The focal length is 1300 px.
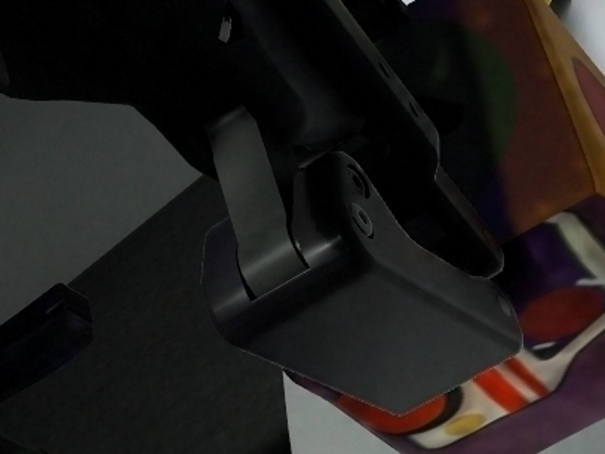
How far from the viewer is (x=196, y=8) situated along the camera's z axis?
0.185 metres

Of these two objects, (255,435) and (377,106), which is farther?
(255,435)

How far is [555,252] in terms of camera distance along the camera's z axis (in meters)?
0.247

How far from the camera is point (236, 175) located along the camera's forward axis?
198mm

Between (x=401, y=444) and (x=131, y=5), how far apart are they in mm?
140

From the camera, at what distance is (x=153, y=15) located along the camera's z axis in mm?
183

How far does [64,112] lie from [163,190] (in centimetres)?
20.0

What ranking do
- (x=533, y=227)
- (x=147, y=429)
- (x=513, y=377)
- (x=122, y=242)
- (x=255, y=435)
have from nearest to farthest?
(x=533, y=227) → (x=513, y=377) → (x=255, y=435) → (x=147, y=429) → (x=122, y=242)

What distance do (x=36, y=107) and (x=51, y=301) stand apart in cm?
106.1

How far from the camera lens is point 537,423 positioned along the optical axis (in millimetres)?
290

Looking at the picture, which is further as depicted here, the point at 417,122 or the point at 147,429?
the point at 147,429

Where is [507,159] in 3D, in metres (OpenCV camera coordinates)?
(0.040, -0.013, 0.256)

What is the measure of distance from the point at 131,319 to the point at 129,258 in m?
0.093

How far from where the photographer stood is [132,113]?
5.235 feet

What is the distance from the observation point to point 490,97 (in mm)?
267

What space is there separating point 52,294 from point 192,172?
1.187m

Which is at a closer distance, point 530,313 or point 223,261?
point 223,261

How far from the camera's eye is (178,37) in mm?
187

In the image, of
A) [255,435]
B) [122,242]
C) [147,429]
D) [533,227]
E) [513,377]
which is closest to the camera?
[533,227]

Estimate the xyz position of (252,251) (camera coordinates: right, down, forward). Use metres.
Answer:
(-0.007, 0.004, 0.189)

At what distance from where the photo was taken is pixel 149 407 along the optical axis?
1604 millimetres

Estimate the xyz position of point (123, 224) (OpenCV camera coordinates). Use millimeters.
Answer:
(-238, -3, 1732)

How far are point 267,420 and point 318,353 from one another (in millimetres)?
1297
